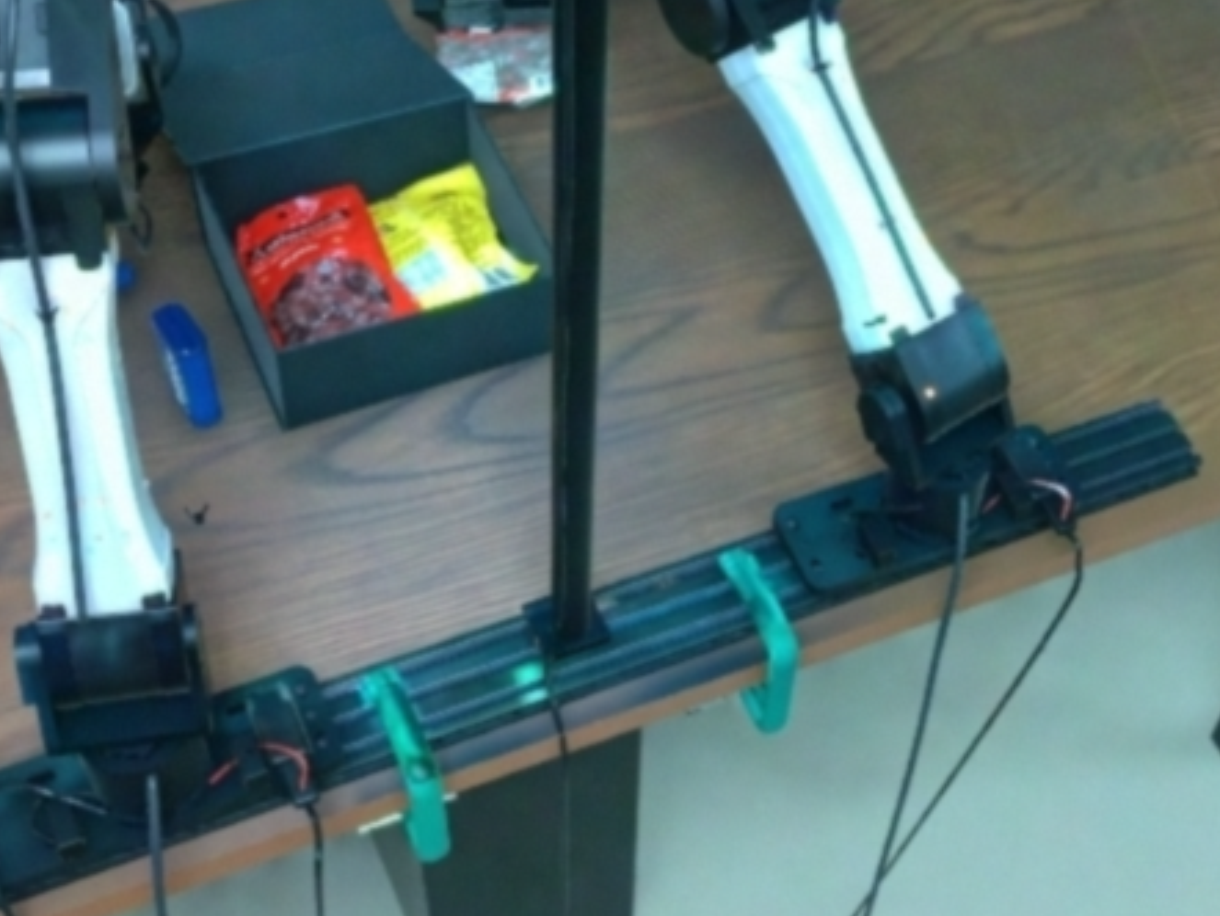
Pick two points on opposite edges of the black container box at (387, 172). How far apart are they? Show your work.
Actual size ≈ 20.8 cm
Opposite edges: (201, 238), (491, 137)
Size in the image = √((491 − 201)² + (238 − 137)²) = 307 px
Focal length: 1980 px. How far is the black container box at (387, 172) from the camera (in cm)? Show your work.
Depth = focal length × actual size / size in the image = 1980 × 20.8 / 307 = 134.1 cm
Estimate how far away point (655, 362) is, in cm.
137.8
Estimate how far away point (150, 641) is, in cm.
101.1
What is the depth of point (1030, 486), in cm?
129.2
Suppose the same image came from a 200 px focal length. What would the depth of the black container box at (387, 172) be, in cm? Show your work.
Depth = focal length × actual size / size in the image = 200 × 20.8 / 307 = 13.6 cm
